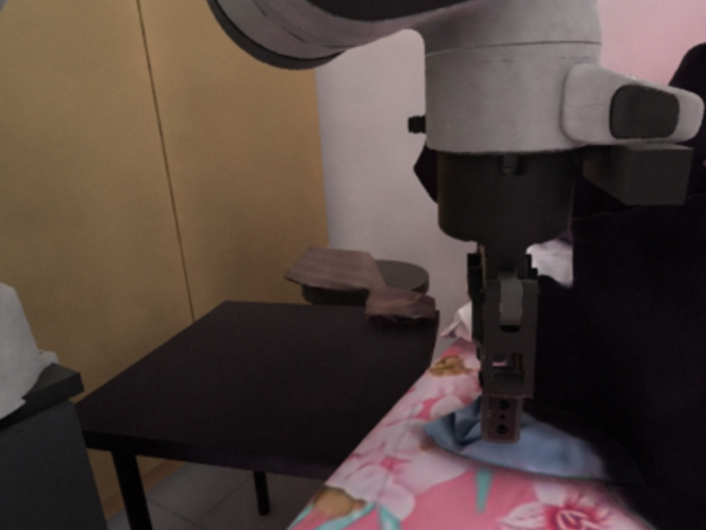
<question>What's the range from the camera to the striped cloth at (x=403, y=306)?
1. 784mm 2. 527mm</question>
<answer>1.</answer>
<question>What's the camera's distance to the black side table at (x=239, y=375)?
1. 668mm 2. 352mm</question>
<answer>1.</answer>
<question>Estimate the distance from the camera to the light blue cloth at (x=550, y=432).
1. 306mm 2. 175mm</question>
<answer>1.</answer>
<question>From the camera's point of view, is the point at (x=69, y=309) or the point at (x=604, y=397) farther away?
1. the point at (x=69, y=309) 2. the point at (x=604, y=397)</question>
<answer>1.</answer>
